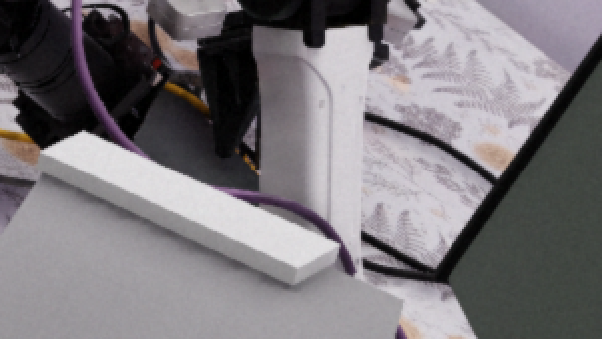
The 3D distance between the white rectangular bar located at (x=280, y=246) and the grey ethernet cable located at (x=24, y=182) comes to 2.4 ft.
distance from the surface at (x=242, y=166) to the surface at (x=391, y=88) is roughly 0.9 ft
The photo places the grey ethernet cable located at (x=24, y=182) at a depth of 9.3 ft.
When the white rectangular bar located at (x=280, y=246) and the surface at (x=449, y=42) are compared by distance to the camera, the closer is the white rectangular bar located at (x=280, y=246).
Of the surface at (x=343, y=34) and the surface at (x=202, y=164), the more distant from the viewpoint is the surface at (x=202, y=164).
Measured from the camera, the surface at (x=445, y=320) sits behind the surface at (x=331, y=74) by 1.4 ft.
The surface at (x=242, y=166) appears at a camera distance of 9.7 ft.
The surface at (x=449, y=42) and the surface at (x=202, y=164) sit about 1.4 ft from each other.
